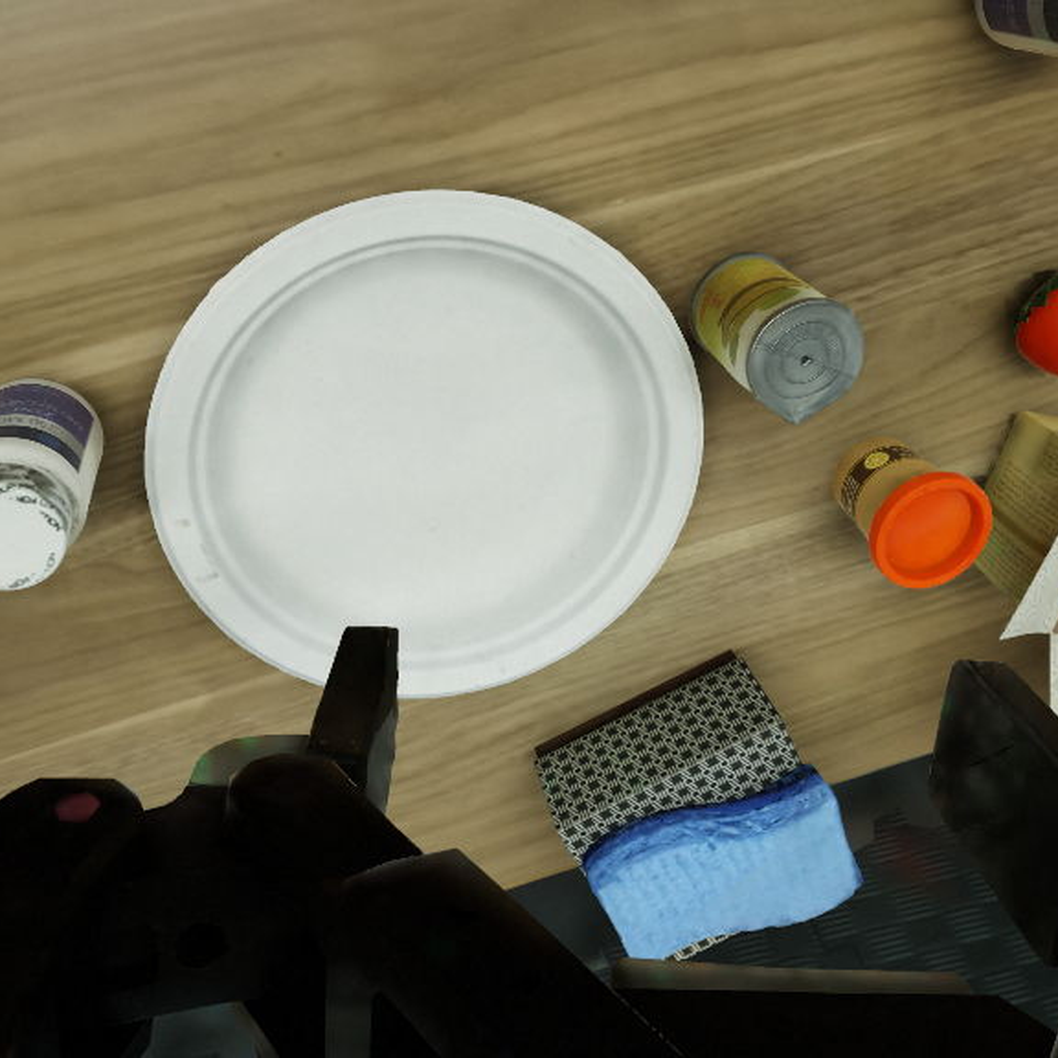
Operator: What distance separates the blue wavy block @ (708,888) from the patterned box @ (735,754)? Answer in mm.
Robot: 60 mm
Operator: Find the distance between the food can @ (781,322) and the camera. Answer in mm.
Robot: 410 mm
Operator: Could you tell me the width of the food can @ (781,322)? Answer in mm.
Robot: 41 mm
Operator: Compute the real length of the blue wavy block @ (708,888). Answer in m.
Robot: 0.11 m
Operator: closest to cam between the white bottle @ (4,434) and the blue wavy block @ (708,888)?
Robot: The white bottle
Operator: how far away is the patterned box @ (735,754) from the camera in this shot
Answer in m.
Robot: 0.51 m
